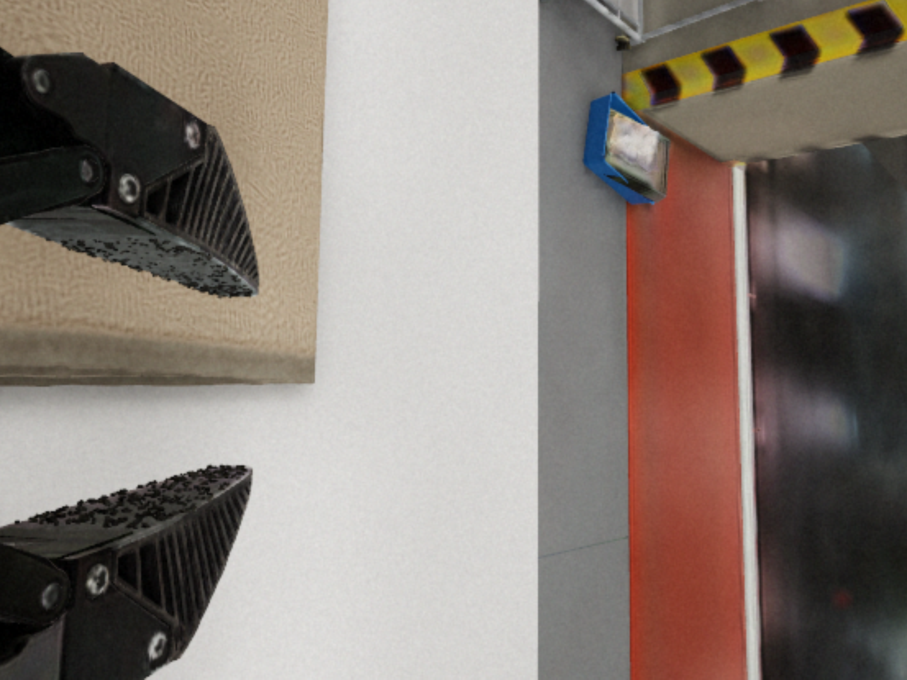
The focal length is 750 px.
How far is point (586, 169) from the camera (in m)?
2.003
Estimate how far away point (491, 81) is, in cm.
41.4
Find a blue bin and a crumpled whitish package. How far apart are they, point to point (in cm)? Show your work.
Blue bin: pixel (597, 146), depth ≈ 196.3 cm
Crumpled whitish package: pixel (643, 138), depth ≈ 203.2 cm
Gap in the image plane ≈ 13.6 cm
Depth gap = 203.2 - 196.3 = 6.9 cm
Straight-line distance = √(gap in the image plane² + depth gap²) = √(13.6² + 6.9²) = 15.3 cm
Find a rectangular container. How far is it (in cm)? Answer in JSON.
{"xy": [633, 172], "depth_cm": 202.7}
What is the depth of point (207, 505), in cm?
15.7
